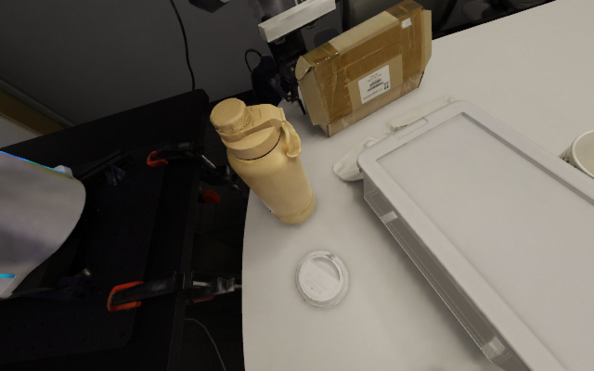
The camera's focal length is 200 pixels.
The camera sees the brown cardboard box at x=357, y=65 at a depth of 0.41 m.
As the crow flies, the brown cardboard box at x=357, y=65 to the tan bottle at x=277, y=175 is 0.31 m.
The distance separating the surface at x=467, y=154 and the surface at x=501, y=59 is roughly 0.42 m.
